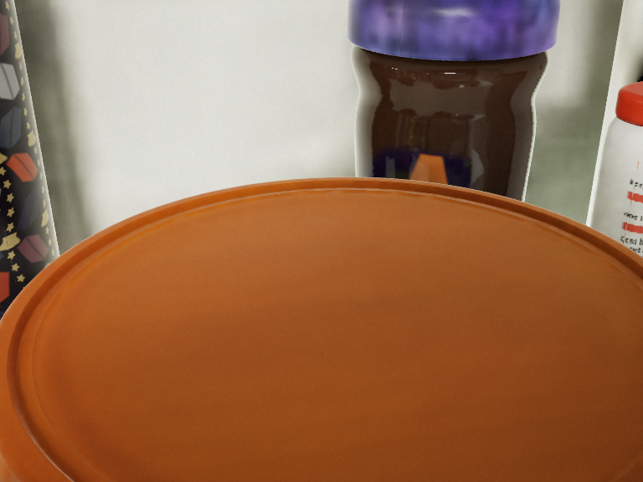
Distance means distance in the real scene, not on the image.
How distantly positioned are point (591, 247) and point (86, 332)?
62mm

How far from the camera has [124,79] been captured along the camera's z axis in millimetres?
306

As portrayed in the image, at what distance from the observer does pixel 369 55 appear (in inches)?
9.38

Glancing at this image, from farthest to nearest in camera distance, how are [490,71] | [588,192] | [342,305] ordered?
[588,192]
[490,71]
[342,305]

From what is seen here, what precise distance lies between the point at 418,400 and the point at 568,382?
0.048 ft

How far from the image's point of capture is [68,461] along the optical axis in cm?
6.2

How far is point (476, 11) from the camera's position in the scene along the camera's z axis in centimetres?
21.5

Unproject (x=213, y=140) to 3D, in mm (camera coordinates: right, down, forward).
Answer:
(-46, -43, 324)

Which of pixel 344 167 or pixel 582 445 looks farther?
pixel 344 167

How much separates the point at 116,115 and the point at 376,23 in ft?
0.432

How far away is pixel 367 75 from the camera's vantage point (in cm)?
24.1

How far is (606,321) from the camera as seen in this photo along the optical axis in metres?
0.081

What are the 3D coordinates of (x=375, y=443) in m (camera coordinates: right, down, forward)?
(0.005, 0.017, 0.064)

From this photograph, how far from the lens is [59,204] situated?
323mm

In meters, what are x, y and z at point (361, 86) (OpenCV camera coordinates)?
(0.013, -0.051, 0.250)

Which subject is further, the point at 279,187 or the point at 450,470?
the point at 279,187

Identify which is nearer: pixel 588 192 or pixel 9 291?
pixel 9 291

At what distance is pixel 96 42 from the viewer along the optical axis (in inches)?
11.71

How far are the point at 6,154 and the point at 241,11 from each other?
109mm

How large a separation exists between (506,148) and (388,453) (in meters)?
0.191

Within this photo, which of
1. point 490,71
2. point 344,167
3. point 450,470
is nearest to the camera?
point 450,470

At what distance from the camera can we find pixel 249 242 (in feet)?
0.323

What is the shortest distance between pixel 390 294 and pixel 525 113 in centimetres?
17.4
